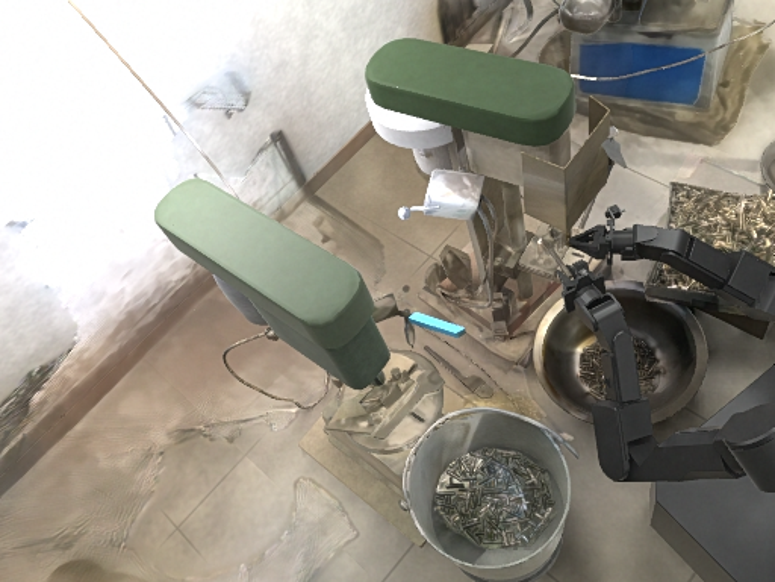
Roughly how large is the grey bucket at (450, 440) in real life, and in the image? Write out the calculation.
Real size: about 42.9 cm
Edges: (404, 469), (567, 513)
Size in pixels = sqrt((567 - 404)^2 + (513 - 469)^2) = 169 px
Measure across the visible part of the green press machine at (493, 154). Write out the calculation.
Real size: about 57.2 cm
Edges: (369, 61), (578, 218)
Size in pixels = sqrt((578 - 369)^2 + (218 - 61)^2) = 261 px
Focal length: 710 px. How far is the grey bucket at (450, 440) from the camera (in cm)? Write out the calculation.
Distance from the camera = focal length * real size / size in pixels = 710 * 42.9 / 169 = 180.2 cm
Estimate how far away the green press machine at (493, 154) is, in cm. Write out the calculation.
Distance from the camera = focal length * real size / size in pixels = 710 * 57.2 / 261 = 155.6 cm
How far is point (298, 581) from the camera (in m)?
1.987
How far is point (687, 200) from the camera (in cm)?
203.2
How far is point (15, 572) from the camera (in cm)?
221.3
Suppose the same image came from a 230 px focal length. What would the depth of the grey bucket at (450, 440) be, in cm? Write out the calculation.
Distance from the camera = focal length * real size / size in pixels = 230 * 42.9 / 169 = 58.4 cm
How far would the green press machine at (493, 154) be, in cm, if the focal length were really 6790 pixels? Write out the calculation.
Distance from the camera = focal length * real size / size in pixels = 6790 * 57.2 / 261 = 1488.1 cm
